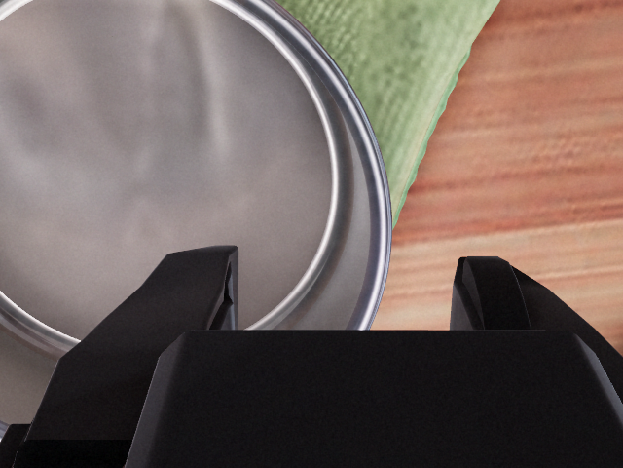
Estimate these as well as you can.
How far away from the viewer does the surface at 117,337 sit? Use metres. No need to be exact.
approximately 0.09 metres
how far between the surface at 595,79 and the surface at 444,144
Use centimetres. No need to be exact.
approximately 3 centimetres
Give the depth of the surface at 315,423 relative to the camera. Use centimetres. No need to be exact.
approximately 4 centimetres
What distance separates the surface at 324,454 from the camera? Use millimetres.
approximately 42 millimetres
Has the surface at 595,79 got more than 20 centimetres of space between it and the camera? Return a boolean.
false
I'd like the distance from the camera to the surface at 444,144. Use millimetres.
approximately 175 millimetres
